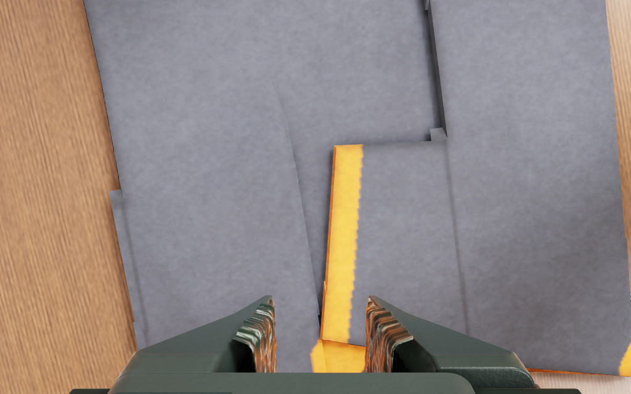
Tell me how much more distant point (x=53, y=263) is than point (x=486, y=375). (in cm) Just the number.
13.3
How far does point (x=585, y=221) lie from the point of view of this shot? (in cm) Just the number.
20.8
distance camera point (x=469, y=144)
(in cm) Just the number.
20.4
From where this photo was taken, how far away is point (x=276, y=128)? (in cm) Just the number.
20.4
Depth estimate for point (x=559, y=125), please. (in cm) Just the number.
20.4
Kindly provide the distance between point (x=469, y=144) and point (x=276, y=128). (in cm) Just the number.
9.6
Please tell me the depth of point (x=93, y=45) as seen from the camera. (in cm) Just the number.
20.1
